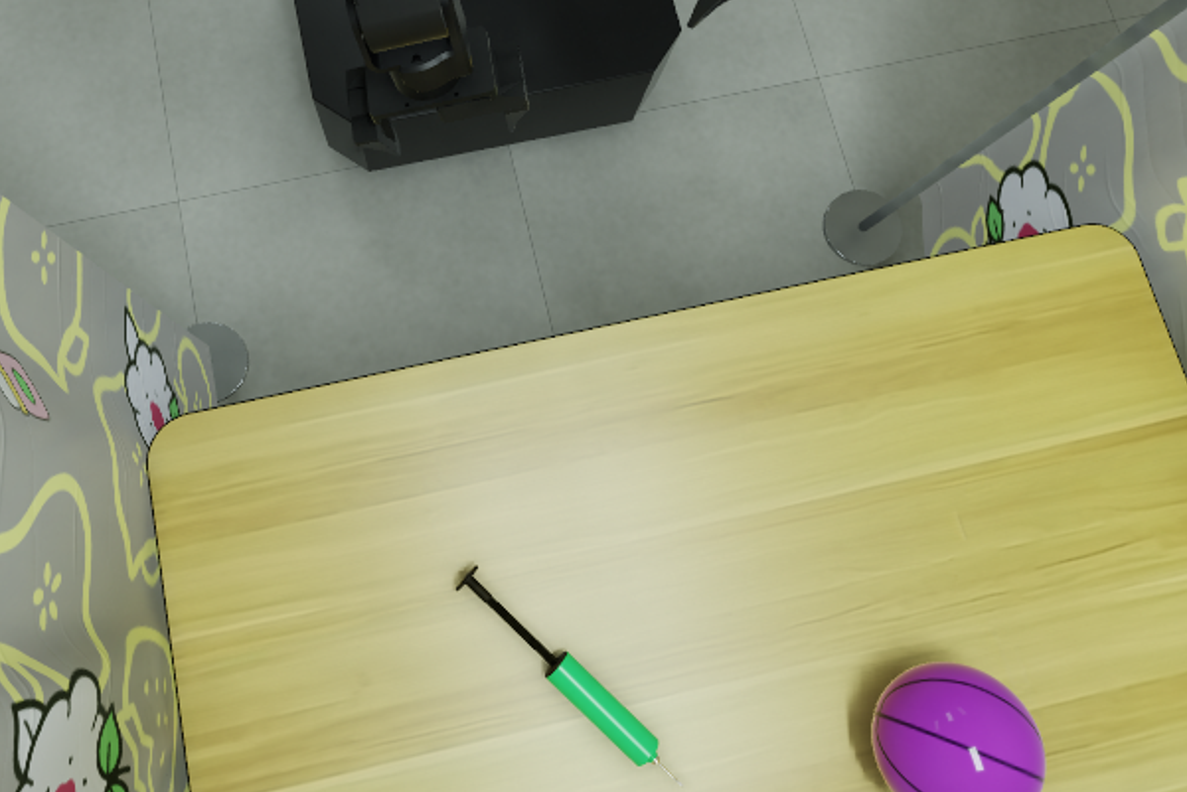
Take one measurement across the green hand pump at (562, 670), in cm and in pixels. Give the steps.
Actual span ~ 25.9 cm
Edges: (464, 576), (682, 785)
Apparent span = sqrt((682 - 464)**2 + (785 - 576)**2) = 302 px
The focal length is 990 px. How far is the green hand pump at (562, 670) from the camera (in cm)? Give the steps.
Depth = focal length * actual span / apparent span = 990 * 25.9 / 302 = 84.9 cm
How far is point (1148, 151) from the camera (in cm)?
97.8
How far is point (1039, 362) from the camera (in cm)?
98.3
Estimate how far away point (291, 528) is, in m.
0.924
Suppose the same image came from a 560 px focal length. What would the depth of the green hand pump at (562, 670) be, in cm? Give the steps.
Depth = focal length * actual span / apparent span = 560 * 25.9 / 302 = 48.0 cm
